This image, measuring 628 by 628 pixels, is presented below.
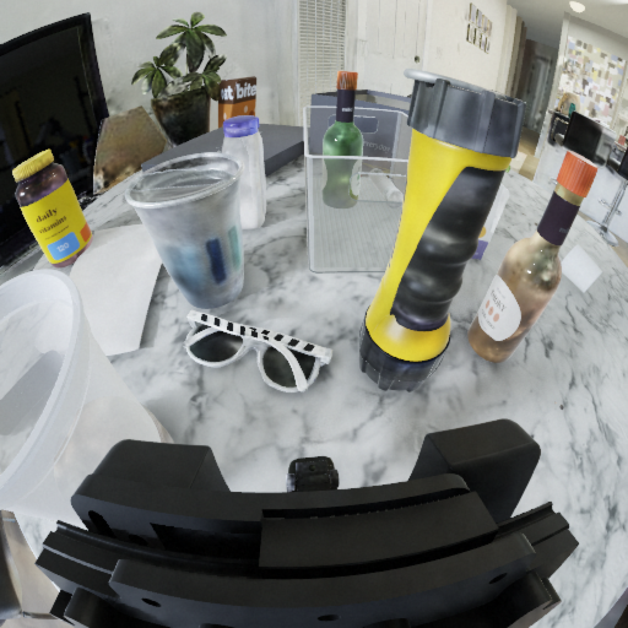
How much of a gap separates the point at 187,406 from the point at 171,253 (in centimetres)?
11.8

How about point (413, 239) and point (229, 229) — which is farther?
point (229, 229)

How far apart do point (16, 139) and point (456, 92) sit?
37.63 inches

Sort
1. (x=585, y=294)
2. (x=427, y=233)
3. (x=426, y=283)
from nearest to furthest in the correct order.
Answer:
(x=427, y=233) < (x=426, y=283) < (x=585, y=294)

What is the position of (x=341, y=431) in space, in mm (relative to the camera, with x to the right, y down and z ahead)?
(19, 81, 202)

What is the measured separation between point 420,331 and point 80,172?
3.061ft

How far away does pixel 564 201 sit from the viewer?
5.35 inches

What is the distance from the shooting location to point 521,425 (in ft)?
0.643

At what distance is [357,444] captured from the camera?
0.195 meters

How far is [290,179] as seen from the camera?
1.549 feet

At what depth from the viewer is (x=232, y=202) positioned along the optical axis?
0.213 m

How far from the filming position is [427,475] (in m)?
0.046

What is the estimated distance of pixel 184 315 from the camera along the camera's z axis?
10.70 inches

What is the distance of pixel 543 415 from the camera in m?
0.199

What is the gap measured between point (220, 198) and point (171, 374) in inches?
5.68

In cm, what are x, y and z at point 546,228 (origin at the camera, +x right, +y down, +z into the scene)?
(15.3, -5.6, 15.5)

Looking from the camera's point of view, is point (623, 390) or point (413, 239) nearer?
point (413, 239)
